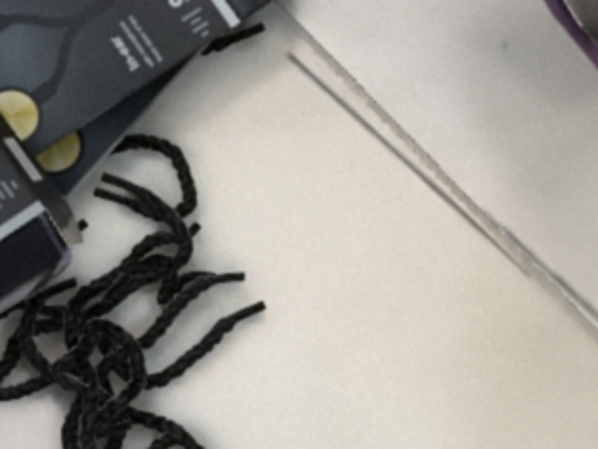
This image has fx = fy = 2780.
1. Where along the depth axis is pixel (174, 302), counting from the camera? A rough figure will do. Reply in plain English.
Somewhere near 108 centimeters.
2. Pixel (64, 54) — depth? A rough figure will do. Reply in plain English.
Roughly 108 centimeters from the viewpoint.
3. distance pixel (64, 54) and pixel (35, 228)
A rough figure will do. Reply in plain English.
Straight line: 7 centimeters.
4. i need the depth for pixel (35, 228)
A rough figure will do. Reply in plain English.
Roughly 106 centimeters.
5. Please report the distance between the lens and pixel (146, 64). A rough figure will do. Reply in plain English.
Roughly 109 centimeters from the viewpoint.
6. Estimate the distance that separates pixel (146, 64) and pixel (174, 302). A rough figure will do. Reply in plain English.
About 9 centimeters apart.
